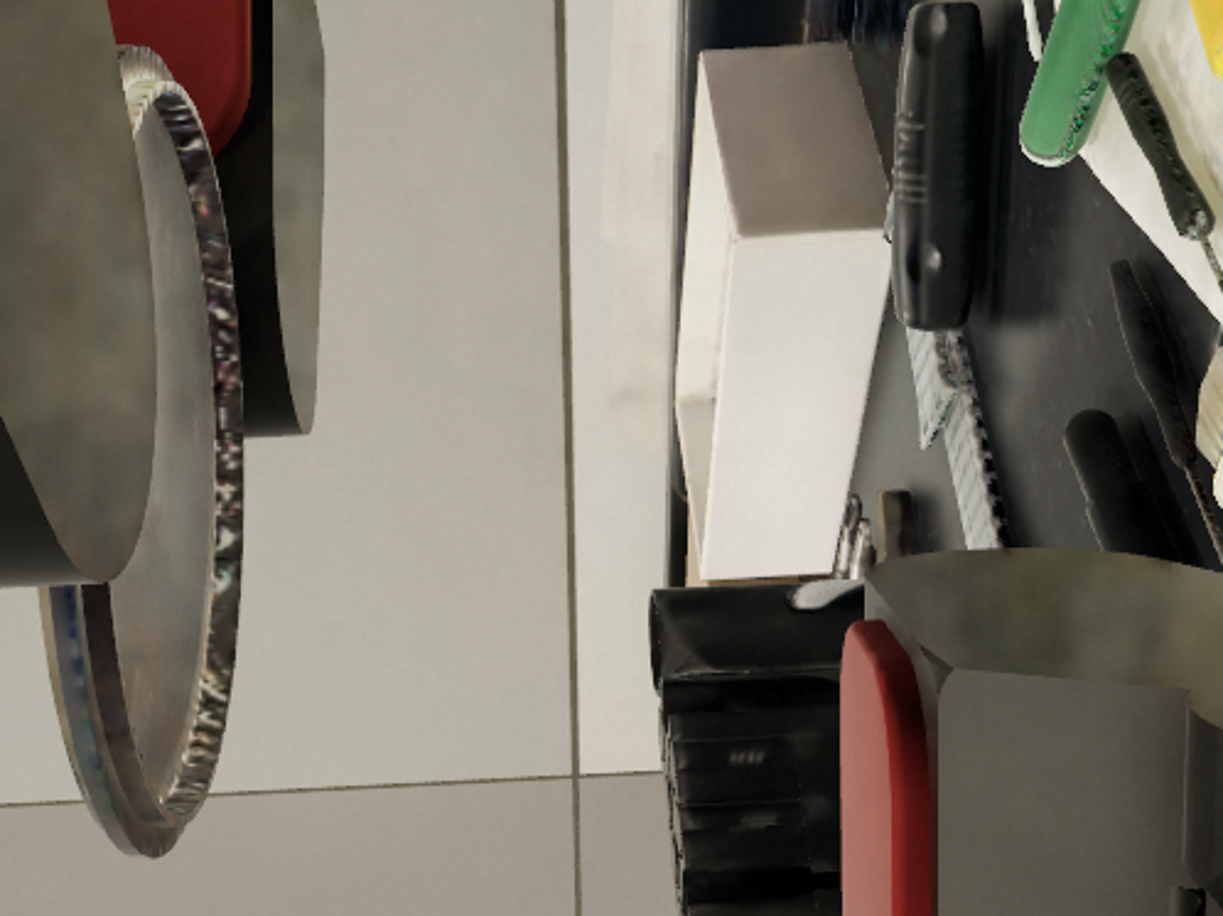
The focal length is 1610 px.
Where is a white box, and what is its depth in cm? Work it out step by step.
Pixel: (769, 462)
Opposite edges: (765, 579), (804, 44)
Apparent span = sqrt((804 - 765)**2 + (579 - 44)**2) = 536 px
Actual span ~ 18.7 cm
Depth = focal length * actual span / apparent span = 1610 * 18.7 / 536 = 56.2 cm
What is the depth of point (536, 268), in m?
0.68
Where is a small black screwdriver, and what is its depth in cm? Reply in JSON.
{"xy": [1170, 163], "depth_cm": 26.8}
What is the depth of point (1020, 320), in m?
0.37
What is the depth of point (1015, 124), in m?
0.37
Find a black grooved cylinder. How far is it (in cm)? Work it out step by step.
Pixel: (944, 286)
Opposite edges: (932, 331), (944, 2)
Apparent span = sqrt((944 - 932)**2 + (331 - 2)**2) = 329 px
Actual span ~ 7.6 cm
Depth = focal length * actual span / apparent span = 1610 * 7.6 / 329 = 37.2 cm
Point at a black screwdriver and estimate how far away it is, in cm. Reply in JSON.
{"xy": [1123, 502], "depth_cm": 29.6}
